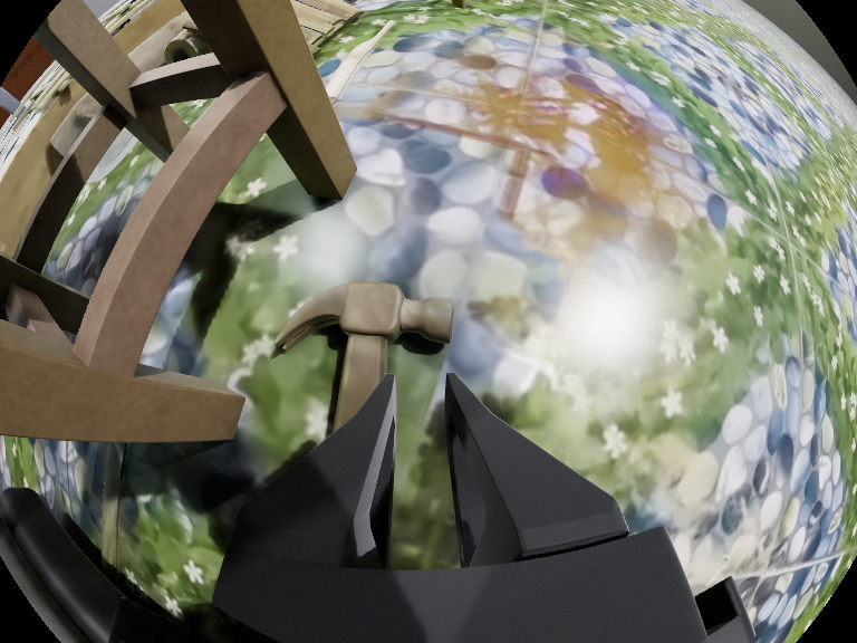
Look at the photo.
finger-to-thin pale strip near [359, 53] gap: 42.9 centimeters
shift to point the fingers at the brown wooden low stool near [283, 69]: left by 7.2 centimeters, then up by 12.7 centimeters
TCP to the brown wooden low stool near [283, 69] along tool axis: 10.1 centimeters
